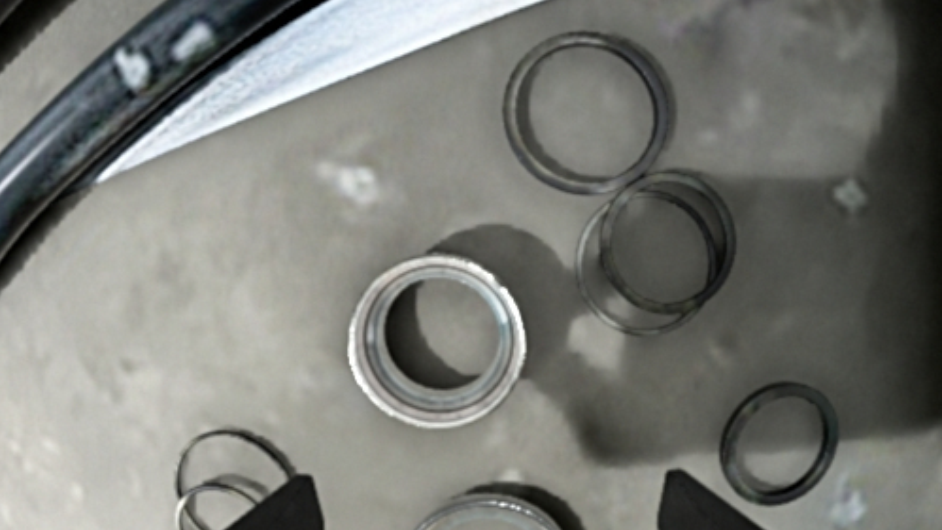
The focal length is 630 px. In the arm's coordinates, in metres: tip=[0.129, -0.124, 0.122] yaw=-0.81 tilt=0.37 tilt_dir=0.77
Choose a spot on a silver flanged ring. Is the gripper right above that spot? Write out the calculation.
Silver flanged ring: pixel (378, 389)
Going straight down, the gripper lands at: (491, 416)
Offset right in the picture ≈ -0.027 m
Offset up in the picture ≈ 0.011 m
Picture right, in the arm's axes = (cos(yaw), sin(yaw)) = (cos(-0.81), sin(-0.81)) = (0.689, -0.724)
Picture up, in the arm's axes = (-sin(yaw), cos(yaw)) = (0.724, 0.689)
Move = offset right × picture right + offset up × picture up = -0.027 × (0.689, -0.724) + 0.011 × (0.724, 0.689) = (-0.011, 0.027) m
New position = tip + move = (0.129, -0.124) + (-0.011, 0.027) = (0.118, -0.097) m
Length of the move = √((-0.011)² + 0.027²) = 0.029 m
Lined up (within 0.02 m)? 0.029 ≥ 0.02, so no
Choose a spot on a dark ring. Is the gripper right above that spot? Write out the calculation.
Dark ring: pixel (740, 412)
Going straight down, the gripper lands at: (491, 416)
Offset right in the picture ≈ 0.067 m
Offset up in the picture ≈ -0.002 m
Picture right, in the arm's axes = (cos(yaw), sin(yaw)) = (cos(-0.81), sin(-0.81)) = (0.689, -0.724)
Picture up, in the arm's axes = (-sin(yaw), cos(yaw)) = (0.724, 0.689)
Move = offset right × picture right + offset up × picture up = 0.067 × (0.689, -0.724) + (-0.002) × (0.724, 0.689) = (0.045, -0.050) m
New position = tip + move = (0.129, -0.124) + (0.045, -0.050) = (0.174, -0.174) m
Length of the move = √(0.045² + (-0.050)²) = 0.067 m
Lined up (within 0.02 m)? 0.067 ≥ 0.02, so no
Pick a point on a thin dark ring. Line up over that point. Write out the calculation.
Thin dark ring: pixel (584, 40)
Going straight down, the gripper lands at: (491, 416)
Offset right in the picture ≈ 0.025 m
Offset up in the picture ≈ 0.098 m
Picture right, in the arm's axes = (cos(yaw), sin(yaw)) = (cos(-0.81), sin(-0.81)) = (0.689, -0.724)
Picture up, in the arm's axes = (-sin(yaw), cos(yaw)) = (0.724, 0.689)
Move = offset right × picture right + offset up × picture up = 0.025 × (0.689, -0.724) + 0.098 × (0.724, 0.689) = (0.088, 0.049) m
New position = tip + move = (0.129, -0.124) + (0.088, 0.049) = (0.217, -0.075) m
Length of the move = √(0.088² + 0.049²) = 0.101 m
Lined up already (within 0.02 m)? 0.101 ≥ 0.02, so no
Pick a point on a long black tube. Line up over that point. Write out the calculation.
Long black tube: pixel (144, 48)
Going straight down, the gripper lands at: (491, 416)
Offset right in the picture ≈ -0.084 m
Offset up in the picture ≈ 0.095 m
Picture right, in the arm's axes = (cos(yaw), sin(yaw)) = (cos(-0.81), sin(-0.81)) = (0.689, -0.724)
Picture up, in the arm's axes = (-sin(yaw), cos(yaw)) = (0.724, 0.689)
Move = offset right × picture right + offset up × picture up = -0.084 × (0.689, -0.724) + 0.095 × (0.724, 0.689) = (0.011, 0.126) m
New position = tip + move = (0.129, -0.124) + (0.011, 0.126) = (0.140, 0.002) m
Length of the move = √(0.011² + 0.126²) = 0.126 m
Lined up already (within 0.02 m)? 0.126 ≥ 0.02, so no
